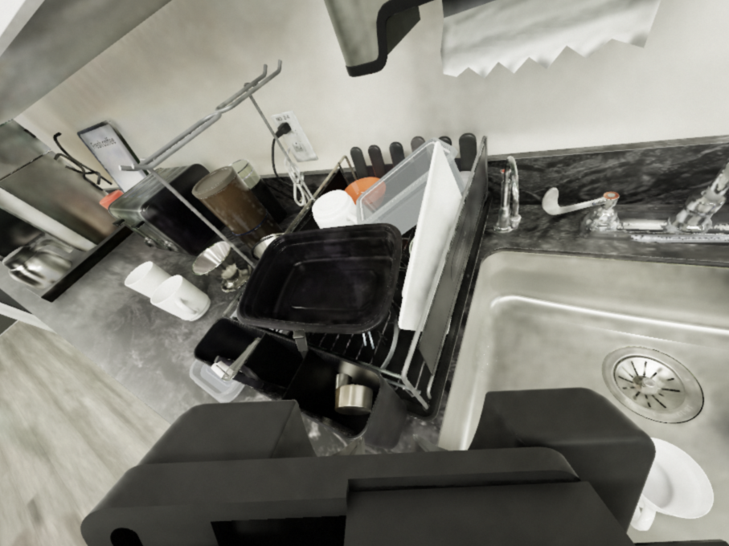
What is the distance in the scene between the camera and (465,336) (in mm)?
424

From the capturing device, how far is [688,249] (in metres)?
0.347

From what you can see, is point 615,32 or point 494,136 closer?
point 615,32

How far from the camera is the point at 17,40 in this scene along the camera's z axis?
30.7cm

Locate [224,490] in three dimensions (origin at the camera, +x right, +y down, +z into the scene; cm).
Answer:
(-1.6, 2.6, 3.2)

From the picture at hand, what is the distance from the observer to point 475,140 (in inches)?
16.56

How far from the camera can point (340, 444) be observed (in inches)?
14.49

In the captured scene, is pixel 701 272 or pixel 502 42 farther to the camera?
pixel 701 272

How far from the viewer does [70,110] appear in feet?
3.156

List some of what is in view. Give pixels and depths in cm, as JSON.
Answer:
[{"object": "paper towel", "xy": [534, 22], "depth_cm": 21.9}, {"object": "steel coffee dripper", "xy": [214, 263], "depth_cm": 68.4}, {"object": "black tray", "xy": [290, 283], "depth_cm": 42.0}, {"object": "brown cylindrical container", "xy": [243, 219], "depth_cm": 62.9}]

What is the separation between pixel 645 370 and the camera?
1.344 ft

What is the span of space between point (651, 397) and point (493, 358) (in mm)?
231

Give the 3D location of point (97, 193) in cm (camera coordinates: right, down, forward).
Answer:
(-107.0, -32.3, 112.9)

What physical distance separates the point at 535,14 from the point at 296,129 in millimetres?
502

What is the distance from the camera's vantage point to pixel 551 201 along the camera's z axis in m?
0.372

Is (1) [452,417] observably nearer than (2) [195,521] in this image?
No

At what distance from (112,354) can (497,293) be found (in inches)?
36.91

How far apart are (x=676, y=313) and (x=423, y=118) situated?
0.536 m
